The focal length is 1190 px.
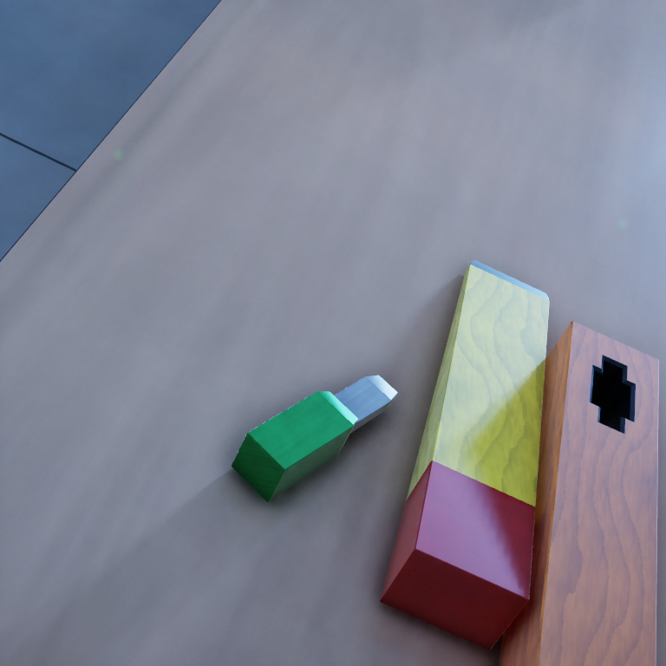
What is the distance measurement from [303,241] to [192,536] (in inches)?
4.33

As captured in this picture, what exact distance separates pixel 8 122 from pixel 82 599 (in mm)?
1396

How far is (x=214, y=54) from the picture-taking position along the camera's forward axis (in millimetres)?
385

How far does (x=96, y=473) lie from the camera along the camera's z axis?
0.251 metres

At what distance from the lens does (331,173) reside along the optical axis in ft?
1.185

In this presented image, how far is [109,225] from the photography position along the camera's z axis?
1.011 ft

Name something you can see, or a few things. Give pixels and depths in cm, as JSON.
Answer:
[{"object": "wedge", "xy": [451, 532], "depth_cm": 25.1}, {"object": "green block", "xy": [283, 444], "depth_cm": 25.9}]

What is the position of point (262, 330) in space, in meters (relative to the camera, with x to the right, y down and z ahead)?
(-0.018, -0.001, 0.301)

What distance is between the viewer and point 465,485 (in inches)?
10.44

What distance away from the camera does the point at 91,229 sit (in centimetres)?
30.5

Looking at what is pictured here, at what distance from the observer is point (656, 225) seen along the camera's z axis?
0.410 metres

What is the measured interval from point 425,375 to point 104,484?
97 mm

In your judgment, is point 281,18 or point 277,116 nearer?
point 277,116

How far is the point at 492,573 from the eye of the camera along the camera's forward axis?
0.246 m

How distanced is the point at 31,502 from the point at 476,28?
0.299m

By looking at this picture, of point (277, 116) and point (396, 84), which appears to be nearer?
point (277, 116)

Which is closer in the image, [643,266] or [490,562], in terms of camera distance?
[490,562]

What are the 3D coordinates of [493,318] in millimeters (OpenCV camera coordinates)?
(44, -4, 328)
